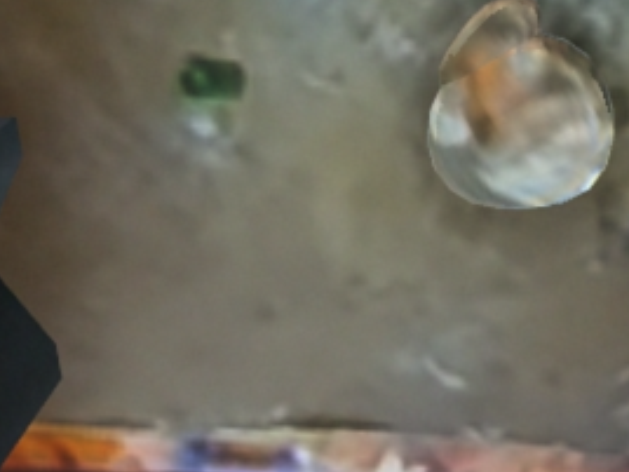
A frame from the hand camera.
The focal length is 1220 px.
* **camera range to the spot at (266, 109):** 5 in
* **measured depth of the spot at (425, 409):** 5 in
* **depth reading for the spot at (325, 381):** 5 in
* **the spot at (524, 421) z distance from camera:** 5 in
